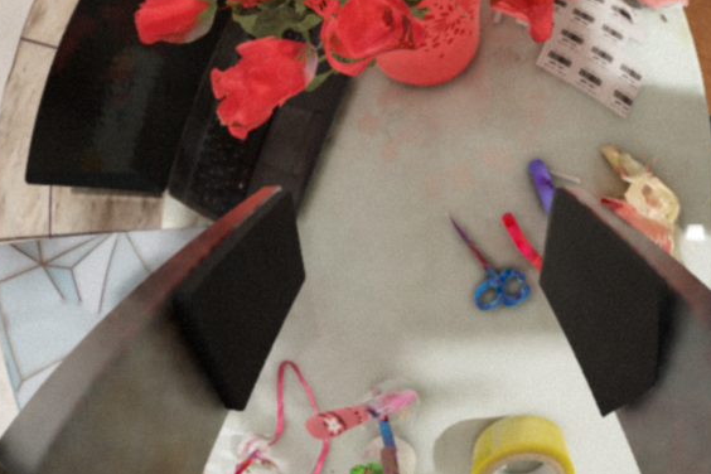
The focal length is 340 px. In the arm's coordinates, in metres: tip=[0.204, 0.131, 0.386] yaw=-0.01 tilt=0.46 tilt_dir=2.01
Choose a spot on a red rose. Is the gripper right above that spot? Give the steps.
Red rose: pixel (366, 27)
Spot straight below the gripper: (474, 228)
Error right in the picture: about -0.029 m
Error up in the picture: about 0.081 m
Picture right, in the arm's axes = (cos(yaw), sin(yaw)) = (cos(-0.01), sin(-0.01)) = (1.000, -0.010)
Picture up, in the arm's axes = (-sin(yaw), cos(yaw)) = (0.010, 1.000)
Move = error right * picture right + error up * picture up = -0.029 * (1.000, -0.010) + 0.081 * (0.010, 1.000) = (-0.028, 0.081) m
Target = tip + move = (0.204, 0.131) + (-0.028, 0.081) = (0.176, 0.212) m
Distance to move = sqrt((-0.028)^2 + 0.081^2) = 0.086 m
Lined up (within 0.02 m)? 0.086 >= 0.02, so no
